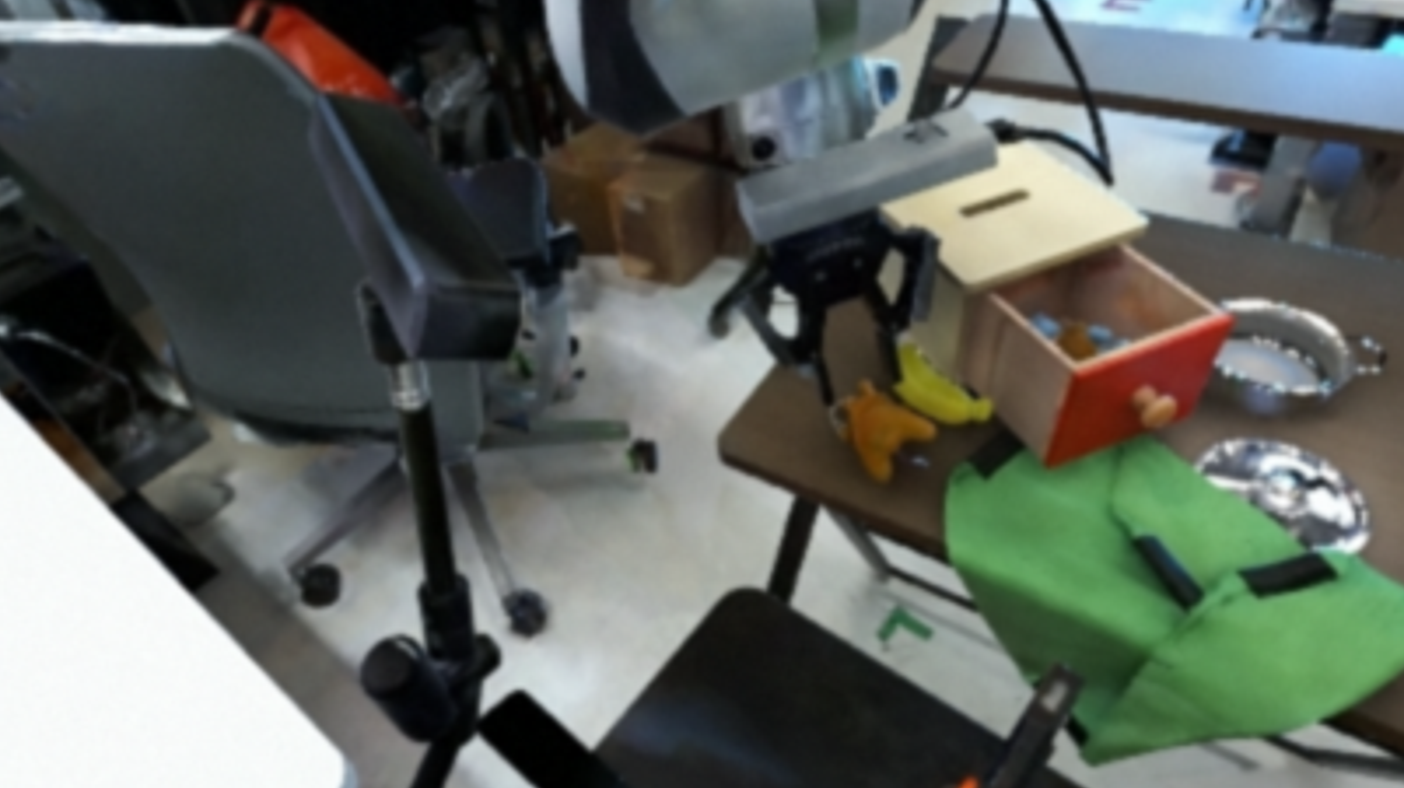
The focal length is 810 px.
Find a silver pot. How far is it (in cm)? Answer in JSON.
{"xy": [1255, 355], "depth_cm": 61.8}
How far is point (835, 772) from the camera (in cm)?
41.7
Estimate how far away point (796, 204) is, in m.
0.426
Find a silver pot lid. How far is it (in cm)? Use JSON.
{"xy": [1300, 485], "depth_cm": 52.8}
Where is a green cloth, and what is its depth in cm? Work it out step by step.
Location: (1129, 527)
Edges: (1085, 761), (1235, 494)
Apparent size = √((1235 − 1085)² + (761 − 494)²) = 306 px
True size ≈ 19.6 cm
Distance = focal length × true size ÷ apparent size = 810 × 19.6 ÷ 306 = 51.9 cm
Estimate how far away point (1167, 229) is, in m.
0.742
